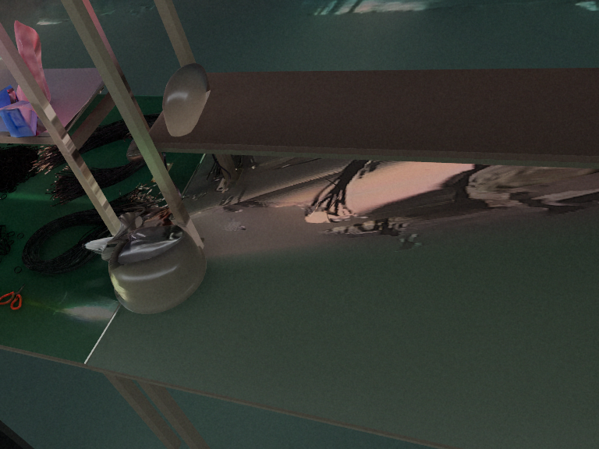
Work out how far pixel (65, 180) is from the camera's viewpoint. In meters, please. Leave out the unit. 2.38
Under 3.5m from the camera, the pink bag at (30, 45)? Yes.
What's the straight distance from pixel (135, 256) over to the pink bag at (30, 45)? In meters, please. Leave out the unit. 0.62
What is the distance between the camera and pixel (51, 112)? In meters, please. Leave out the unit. 1.74
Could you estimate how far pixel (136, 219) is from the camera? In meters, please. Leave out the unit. 2.01
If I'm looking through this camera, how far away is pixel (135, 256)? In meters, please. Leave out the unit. 1.82
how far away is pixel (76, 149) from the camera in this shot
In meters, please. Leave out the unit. 1.84
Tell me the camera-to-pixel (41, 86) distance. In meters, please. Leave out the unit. 1.70
